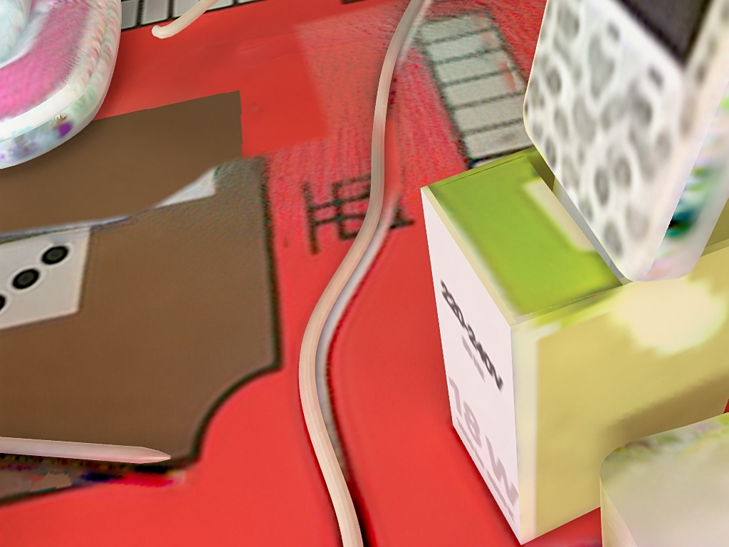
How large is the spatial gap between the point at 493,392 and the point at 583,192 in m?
0.063

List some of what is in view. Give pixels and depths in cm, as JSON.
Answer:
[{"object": "power cord", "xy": [336, 486], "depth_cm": 27.5}]

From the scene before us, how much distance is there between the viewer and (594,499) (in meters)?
0.256

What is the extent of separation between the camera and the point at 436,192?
20.4cm

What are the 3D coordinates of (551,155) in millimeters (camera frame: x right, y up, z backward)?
(48, 30, -196)

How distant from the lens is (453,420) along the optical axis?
0.288 metres

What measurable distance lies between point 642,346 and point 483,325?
0.042m

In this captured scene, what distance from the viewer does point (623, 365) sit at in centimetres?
19.9

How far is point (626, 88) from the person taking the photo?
0.158 metres

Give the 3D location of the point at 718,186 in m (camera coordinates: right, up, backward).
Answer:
(0.068, 0.017, -0.147)

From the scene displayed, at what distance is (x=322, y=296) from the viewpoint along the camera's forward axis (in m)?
0.338

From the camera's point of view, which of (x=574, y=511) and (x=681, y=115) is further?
(x=574, y=511)

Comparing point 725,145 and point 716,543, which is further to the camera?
point 716,543

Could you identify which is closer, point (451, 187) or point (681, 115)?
point (681, 115)

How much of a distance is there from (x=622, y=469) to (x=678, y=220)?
8.3 centimetres

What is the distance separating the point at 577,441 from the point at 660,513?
32 mm

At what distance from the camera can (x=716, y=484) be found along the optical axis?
196 millimetres

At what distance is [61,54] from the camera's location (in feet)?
1.495
